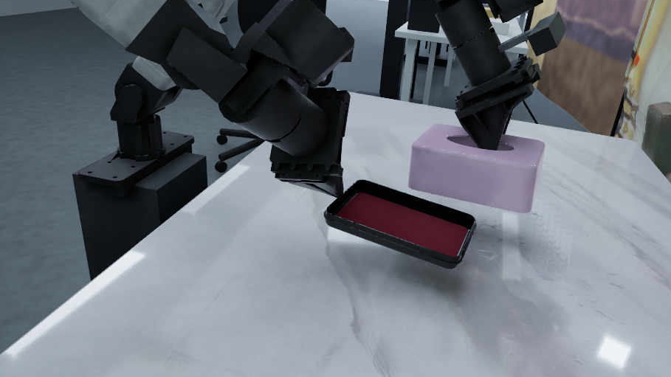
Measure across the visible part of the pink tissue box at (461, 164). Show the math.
True size ≈ 16.2 cm
Endpoints: (410, 156), (540, 178)
Size in pixels = √((540 − 410)² + (178 − 156)²) = 132 px
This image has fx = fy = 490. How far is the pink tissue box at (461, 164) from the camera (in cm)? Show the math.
Depth = focal length × true size ÷ size in pixels = 490 × 16.2 ÷ 132 = 60.1 cm
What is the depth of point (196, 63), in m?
0.371
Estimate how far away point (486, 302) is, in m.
0.558
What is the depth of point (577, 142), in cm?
110.0
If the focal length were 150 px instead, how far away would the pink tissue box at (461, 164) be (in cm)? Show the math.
Depth = focal length × true size ÷ size in pixels = 150 × 16.2 ÷ 132 = 18.4 cm
